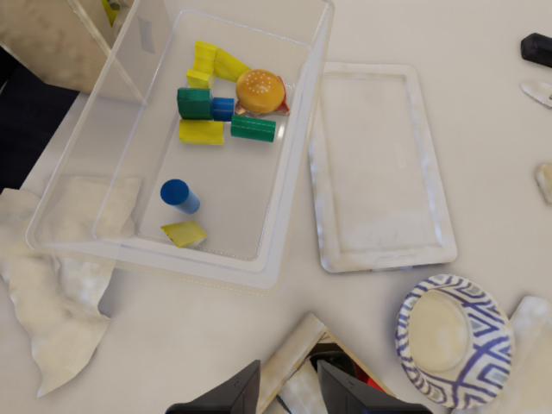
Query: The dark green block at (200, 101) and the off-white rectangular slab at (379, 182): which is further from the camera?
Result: the off-white rectangular slab
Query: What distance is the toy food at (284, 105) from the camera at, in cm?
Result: 32.7 cm
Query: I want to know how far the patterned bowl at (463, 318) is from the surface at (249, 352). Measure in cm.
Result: 29.7 cm
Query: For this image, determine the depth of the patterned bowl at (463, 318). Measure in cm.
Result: 30.6 cm
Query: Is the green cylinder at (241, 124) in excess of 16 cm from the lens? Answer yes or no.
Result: yes
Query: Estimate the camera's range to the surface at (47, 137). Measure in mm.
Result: 1016 mm
